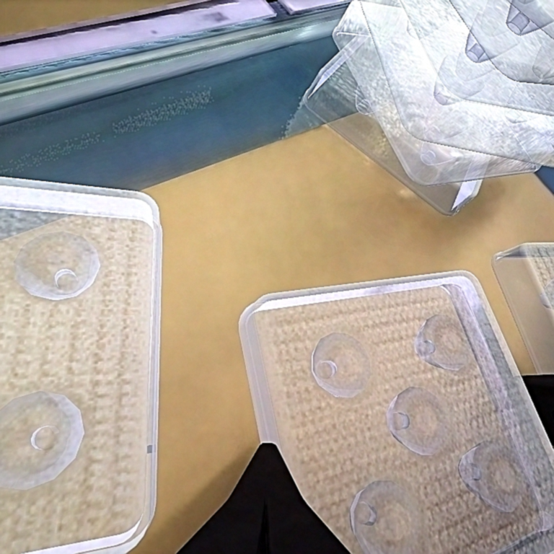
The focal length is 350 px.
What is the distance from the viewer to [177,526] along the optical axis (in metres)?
0.10

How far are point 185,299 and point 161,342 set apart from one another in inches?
0.66

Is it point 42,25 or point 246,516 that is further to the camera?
point 42,25

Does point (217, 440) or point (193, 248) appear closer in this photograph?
point (217, 440)

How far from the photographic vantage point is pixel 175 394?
112 millimetres

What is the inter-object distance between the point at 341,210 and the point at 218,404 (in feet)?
0.34

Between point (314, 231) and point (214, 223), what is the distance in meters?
0.04

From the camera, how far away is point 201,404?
0.11 metres

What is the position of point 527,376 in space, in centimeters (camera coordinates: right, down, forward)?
(9.8, 3.9, 13.9)

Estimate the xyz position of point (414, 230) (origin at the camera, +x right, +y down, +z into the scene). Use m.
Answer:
(0.069, -0.023, 0.178)

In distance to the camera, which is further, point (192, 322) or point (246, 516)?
point (192, 322)

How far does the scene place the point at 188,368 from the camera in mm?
117

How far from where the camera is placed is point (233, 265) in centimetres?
13.7

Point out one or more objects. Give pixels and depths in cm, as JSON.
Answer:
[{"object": "clear plastic tray", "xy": [388, 19], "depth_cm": 15.6}]

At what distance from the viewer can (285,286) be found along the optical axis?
141 millimetres

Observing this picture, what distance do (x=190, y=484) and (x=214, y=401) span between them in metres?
0.02

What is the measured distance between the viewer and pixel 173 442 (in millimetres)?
107

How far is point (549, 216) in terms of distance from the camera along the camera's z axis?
0.733 feet
